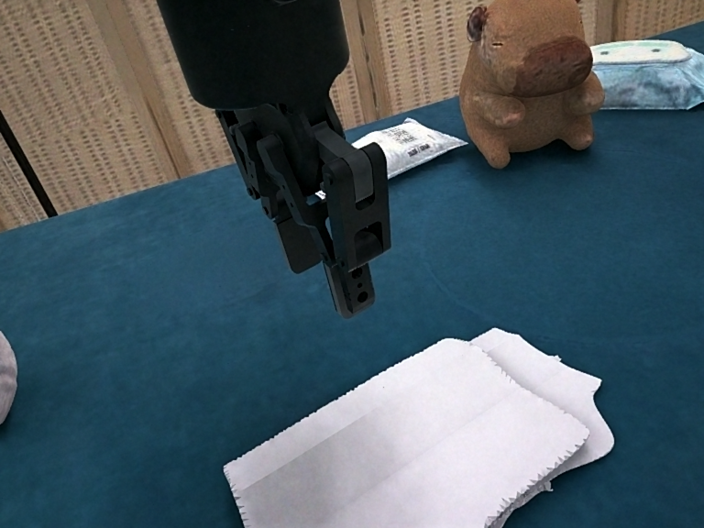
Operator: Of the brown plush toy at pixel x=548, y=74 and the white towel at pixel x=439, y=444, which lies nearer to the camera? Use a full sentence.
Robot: Depth-wise, of the brown plush toy at pixel x=548, y=74 and the white towel at pixel x=439, y=444, the nearer is the white towel.
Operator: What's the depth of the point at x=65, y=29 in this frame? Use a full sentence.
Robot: By my estimate, the point at x=65, y=29 is 122.7cm from the camera.
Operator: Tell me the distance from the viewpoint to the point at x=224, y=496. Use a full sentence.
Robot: From the viewpoint of this photo, the point at x=224, y=496 is 38.7cm away.
